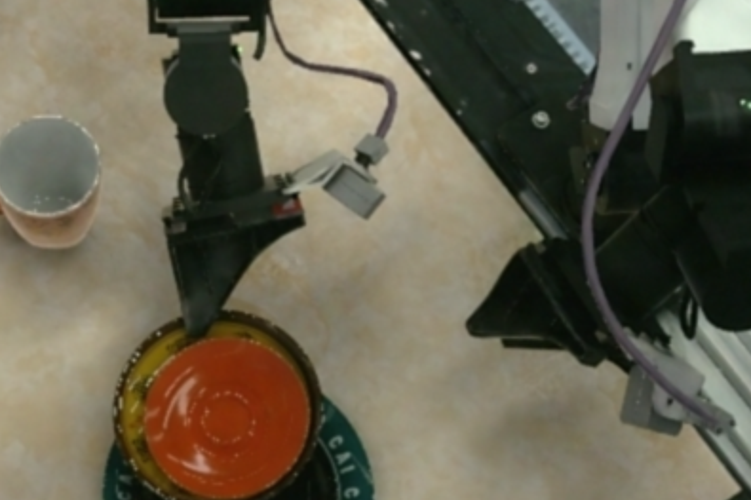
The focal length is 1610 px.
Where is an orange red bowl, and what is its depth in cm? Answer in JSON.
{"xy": [242, 398], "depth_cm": 117.9}
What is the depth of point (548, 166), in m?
1.313
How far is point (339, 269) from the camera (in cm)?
129.3
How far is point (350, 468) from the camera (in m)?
1.214
